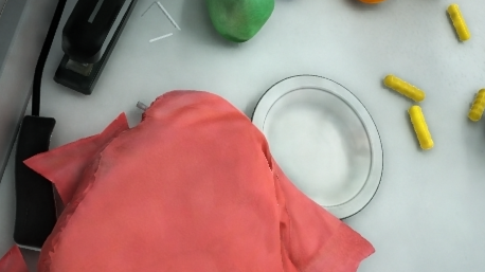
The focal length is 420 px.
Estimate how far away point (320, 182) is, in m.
0.433
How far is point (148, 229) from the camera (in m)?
0.297
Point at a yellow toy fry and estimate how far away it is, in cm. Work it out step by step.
Pixel: (393, 80)
Opposite edges: (384, 77), (424, 99)
Apparent size = sqrt((424 - 384)**2 + (99 - 77)**2) = 46 px
True size ~ 5.5 cm
Depth = focal length * true size / apparent size = 420 * 5.5 / 46 = 50.2 cm
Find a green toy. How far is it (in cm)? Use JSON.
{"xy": [243, 20], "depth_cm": 41.1}
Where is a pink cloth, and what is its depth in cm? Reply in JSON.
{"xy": [163, 221], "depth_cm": 30.3}
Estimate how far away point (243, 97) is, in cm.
43.7
